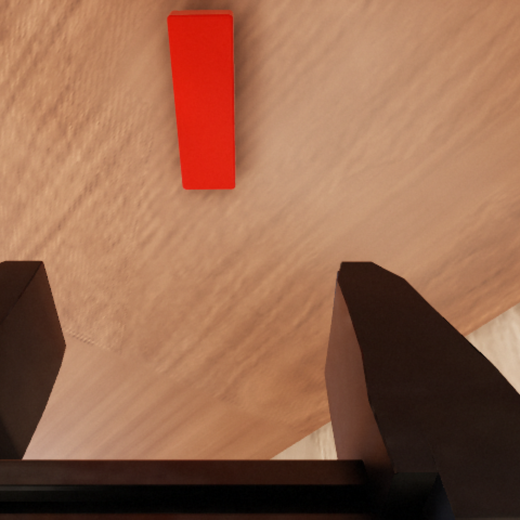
Input: State the lateral offset of the spot at x=29, y=55 with respect to the gripper tips. Answer in inches. Say it as you would aloud.
Output: Left: two inches
Input: Along the tool's pointing axis, how far past the tip is the spot at x=379, y=182 in inches? Say it as you would aloud.
Output: Three inches
Input: Is the spot at x=379, y=182 to your left, gripper-wise?
Output: No
Input: How far must you still advance to be level with the spot at x=29, y=55 in inches? Say it as you would aloud.
Output: Three inches
